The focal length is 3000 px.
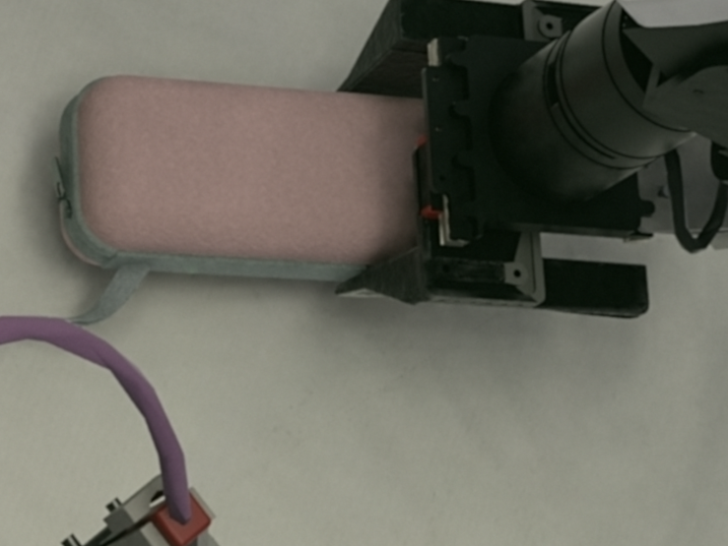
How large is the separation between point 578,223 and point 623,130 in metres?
0.080

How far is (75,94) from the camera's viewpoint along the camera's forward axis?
3.949ft

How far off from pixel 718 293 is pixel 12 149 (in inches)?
12.66

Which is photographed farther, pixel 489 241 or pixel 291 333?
pixel 291 333

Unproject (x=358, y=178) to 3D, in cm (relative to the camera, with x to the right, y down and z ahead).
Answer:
(-0.2, -3.7, 116.6)

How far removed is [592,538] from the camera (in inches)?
49.07

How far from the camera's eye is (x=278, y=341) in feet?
3.974

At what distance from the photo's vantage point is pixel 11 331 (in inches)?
26.63

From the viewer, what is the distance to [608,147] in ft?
3.532

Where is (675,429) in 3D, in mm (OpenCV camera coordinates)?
(133, 67, 1277)

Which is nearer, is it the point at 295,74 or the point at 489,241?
the point at 489,241

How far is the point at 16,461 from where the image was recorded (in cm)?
115.2

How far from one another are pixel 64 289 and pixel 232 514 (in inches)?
4.35

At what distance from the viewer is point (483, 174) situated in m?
1.124

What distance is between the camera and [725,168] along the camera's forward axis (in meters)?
1.085

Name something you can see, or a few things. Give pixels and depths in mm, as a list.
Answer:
- pink case [135,170]: 1129 mm

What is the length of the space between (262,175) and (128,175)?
0.054 m
